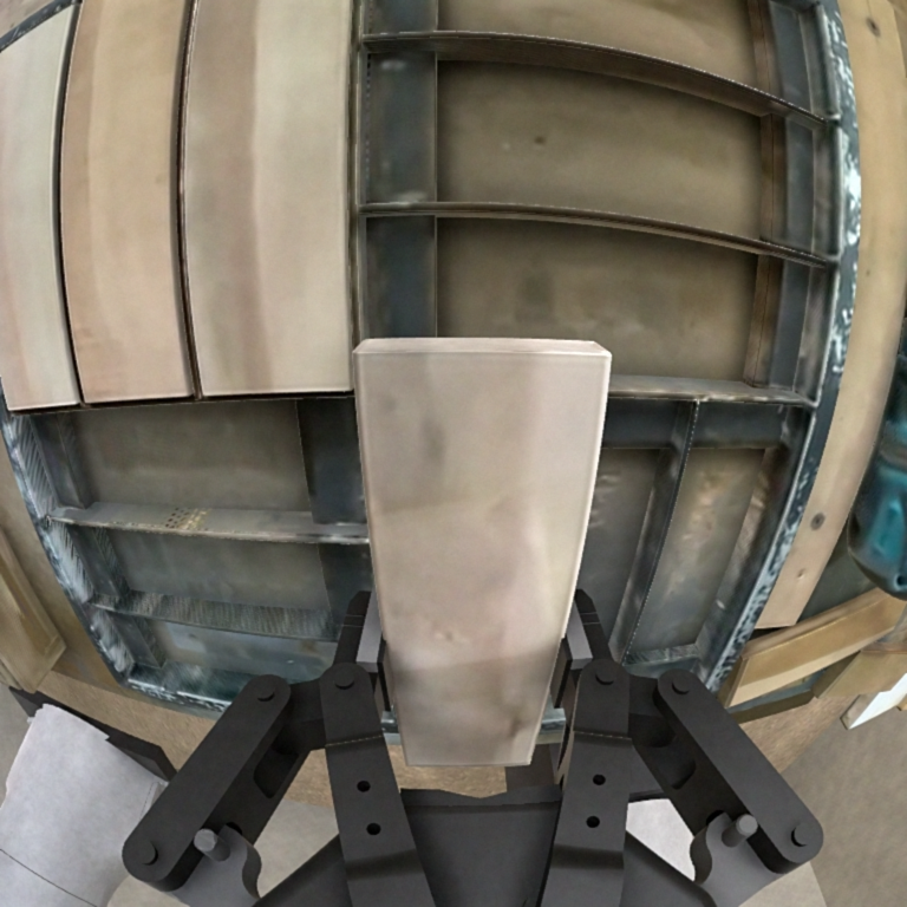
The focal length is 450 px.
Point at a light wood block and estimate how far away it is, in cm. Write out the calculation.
Pixel: (459, 534)
Edges: (370, 552), (582, 552)
Span in pixels = 582 - 370 = 212 px
True span ~ 4.6 cm
Distance = focal length * true span / span in pixels = 450 * 4.6 / 212 = 9.8 cm
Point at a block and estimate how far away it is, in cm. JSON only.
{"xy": [119, 278], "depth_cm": 9.9}
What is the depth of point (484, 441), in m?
0.084
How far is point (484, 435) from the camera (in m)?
0.083
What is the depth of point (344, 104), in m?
0.085
